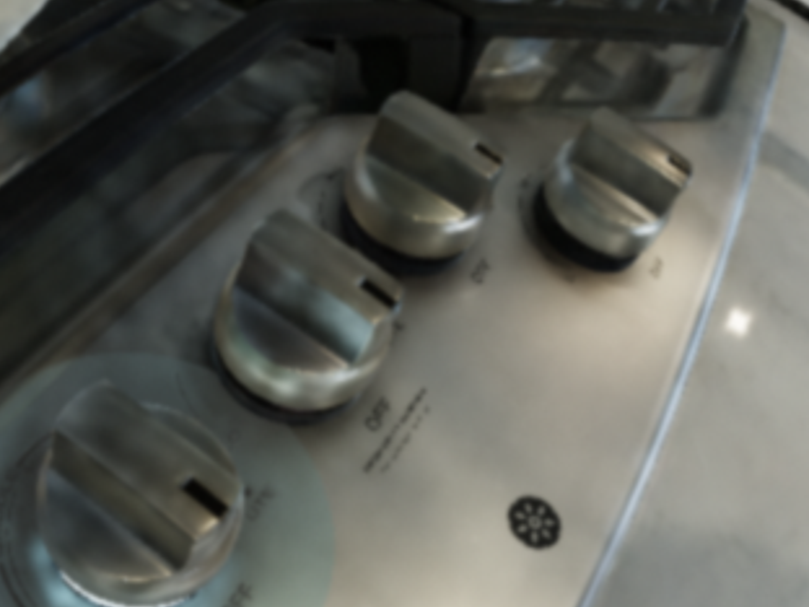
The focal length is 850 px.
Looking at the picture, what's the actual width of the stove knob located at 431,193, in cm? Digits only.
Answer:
4.2
